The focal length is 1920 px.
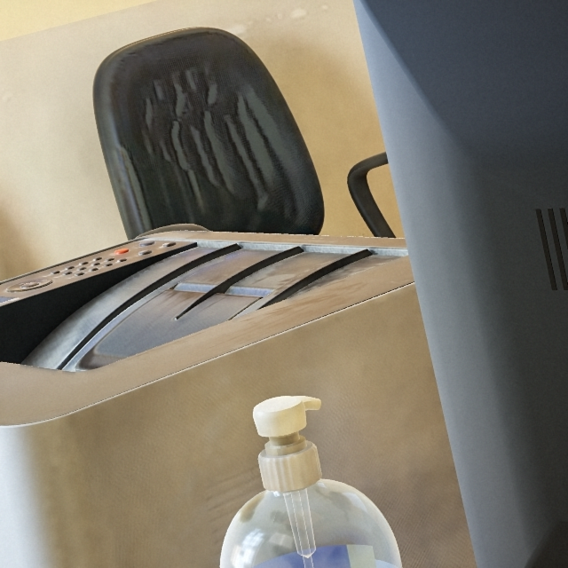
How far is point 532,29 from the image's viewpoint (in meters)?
0.743

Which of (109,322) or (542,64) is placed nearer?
(542,64)

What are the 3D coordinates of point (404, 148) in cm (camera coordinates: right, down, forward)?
(5.1, -5.8, 81.8)

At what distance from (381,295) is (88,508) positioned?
0.759ft

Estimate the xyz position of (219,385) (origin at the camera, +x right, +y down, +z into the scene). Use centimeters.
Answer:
(-3.5, 5.5, 105.1)

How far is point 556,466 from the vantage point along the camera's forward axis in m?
0.780

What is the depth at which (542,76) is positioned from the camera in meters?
0.736

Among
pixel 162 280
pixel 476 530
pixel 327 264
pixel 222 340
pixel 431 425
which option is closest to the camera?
pixel 476 530

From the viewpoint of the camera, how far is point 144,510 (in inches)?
40.21

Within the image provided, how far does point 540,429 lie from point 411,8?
18.1cm

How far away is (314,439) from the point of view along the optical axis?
109.7cm

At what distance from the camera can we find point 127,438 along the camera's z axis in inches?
39.85

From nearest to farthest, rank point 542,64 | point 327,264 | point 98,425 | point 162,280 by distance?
1. point 542,64
2. point 98,425
3. point 327,264
4. point 162,280

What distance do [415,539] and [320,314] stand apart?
155 millimetres

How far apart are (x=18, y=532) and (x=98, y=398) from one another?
8.1 cm

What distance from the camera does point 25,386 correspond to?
1063 millimetres

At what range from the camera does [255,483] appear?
1070mm

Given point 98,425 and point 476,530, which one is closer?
point 476,530

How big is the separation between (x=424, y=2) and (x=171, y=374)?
1.033 feet

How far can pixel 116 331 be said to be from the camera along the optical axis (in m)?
1.283

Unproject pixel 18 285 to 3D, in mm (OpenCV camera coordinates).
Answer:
(-189, 1, 1369)

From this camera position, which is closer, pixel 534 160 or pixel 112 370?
pixel 534 160

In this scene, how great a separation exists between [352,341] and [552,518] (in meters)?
0.335
